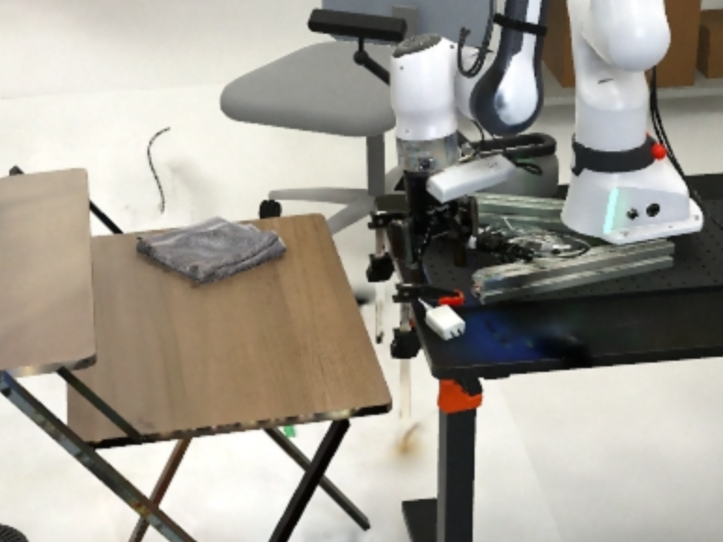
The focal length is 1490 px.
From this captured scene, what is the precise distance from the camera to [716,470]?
311.3 cm

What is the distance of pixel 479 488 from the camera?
3075mm

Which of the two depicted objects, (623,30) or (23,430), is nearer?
(623,30)

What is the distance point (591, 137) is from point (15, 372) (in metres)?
0.94

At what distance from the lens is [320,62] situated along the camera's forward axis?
388.6 centimetres

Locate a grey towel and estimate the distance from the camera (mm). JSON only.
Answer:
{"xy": [204, 260], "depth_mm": 2407}

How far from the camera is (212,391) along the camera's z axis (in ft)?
6.93

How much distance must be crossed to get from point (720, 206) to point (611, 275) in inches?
13.91

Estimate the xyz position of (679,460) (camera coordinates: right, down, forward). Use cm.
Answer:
(66.9, 39.9, 314.5)

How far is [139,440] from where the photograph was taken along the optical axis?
6.608ft

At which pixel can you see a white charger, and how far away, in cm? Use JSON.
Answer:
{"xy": [441, 314], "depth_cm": 221.7}

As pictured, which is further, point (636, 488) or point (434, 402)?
point (434, 402)

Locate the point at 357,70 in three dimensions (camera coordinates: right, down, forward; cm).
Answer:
(-1.0, -51.4, 383.0)

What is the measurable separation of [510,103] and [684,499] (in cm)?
132.0

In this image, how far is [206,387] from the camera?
83.47 inches

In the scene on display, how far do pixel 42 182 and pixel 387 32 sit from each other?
632 millimetres

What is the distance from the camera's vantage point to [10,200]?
94.15 inches

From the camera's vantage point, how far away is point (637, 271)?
2.35 metres

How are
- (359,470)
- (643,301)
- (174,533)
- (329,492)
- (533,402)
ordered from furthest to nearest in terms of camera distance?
(533,402), (359,470), (329,492), (643,301), (174,533)
